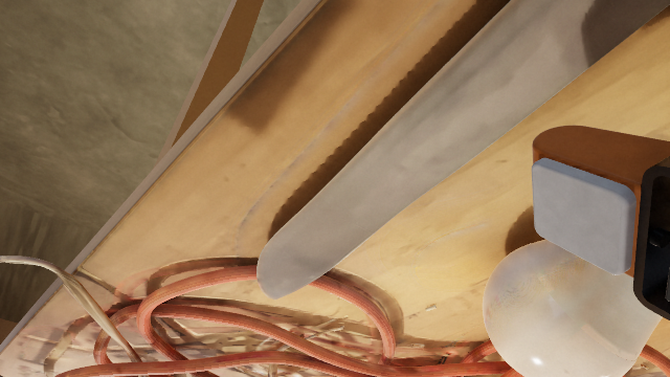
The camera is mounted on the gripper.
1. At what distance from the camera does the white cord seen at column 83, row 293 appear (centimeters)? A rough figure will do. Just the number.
23
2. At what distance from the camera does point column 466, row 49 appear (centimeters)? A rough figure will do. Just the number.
12
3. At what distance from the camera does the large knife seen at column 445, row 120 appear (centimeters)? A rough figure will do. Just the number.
14
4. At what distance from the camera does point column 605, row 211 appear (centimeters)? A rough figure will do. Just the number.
9
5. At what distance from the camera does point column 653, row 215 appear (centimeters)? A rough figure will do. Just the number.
9
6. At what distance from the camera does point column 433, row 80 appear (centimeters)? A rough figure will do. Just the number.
13
